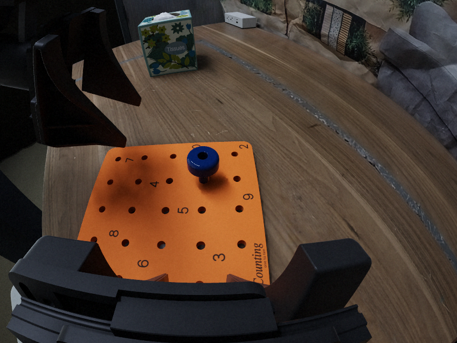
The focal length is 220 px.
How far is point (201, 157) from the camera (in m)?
0.233
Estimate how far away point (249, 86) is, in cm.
40.3
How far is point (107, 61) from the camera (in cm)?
20.0
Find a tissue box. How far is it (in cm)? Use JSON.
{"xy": [178, 43], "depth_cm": 40.5}
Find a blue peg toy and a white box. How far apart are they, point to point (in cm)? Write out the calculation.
Blue peg toy: at (207, 167), depth ≈ 21.5 cm
White box: at (240, 18), depth ≈ 66.9 cm
Difference in the image plane ≈ 58.5 cm
Depth difference = 66.9 − 21.5 = 45.4 cm
Distance = √(difference in the image plane² + depth difference²) = √(58.5² + 45.4²) = 74.1 cm
